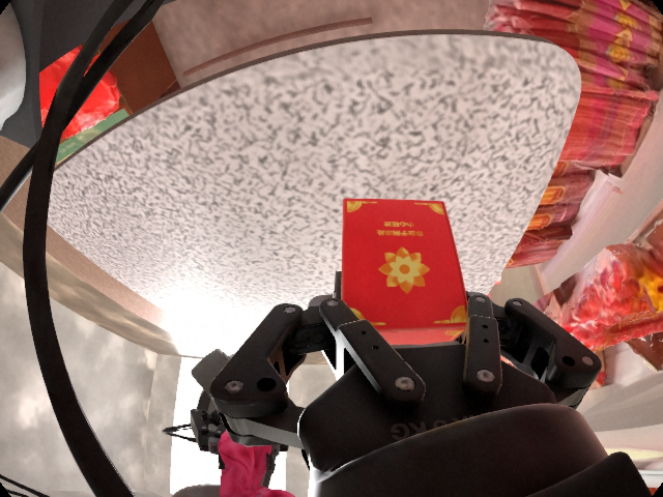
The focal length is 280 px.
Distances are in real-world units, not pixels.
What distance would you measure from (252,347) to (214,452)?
0.255m

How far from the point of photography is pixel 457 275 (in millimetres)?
132

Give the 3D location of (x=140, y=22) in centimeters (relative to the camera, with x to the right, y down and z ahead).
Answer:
(-4.5, -5.3, 3.9)

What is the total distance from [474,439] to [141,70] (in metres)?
0.818

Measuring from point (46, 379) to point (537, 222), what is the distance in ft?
3.546

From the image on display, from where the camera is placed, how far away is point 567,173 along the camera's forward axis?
65.1cm

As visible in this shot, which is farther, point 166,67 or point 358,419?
point 166,67

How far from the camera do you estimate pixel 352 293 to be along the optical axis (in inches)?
5.10

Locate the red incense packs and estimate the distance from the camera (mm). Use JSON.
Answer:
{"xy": [604, 101], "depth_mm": 346}

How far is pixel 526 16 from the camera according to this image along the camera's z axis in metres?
0.275

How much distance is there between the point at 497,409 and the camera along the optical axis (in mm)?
61

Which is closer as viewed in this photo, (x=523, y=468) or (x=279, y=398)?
(x=523, y=468)

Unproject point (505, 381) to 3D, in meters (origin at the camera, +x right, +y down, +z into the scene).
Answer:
(0.056, 0.043, 0.071)

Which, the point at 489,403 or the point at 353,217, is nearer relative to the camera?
the point at 489,403

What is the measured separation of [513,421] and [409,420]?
3.6cm

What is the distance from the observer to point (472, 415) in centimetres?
6.1

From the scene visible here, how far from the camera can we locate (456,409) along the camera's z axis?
0.065 m

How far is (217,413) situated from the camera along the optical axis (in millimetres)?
299
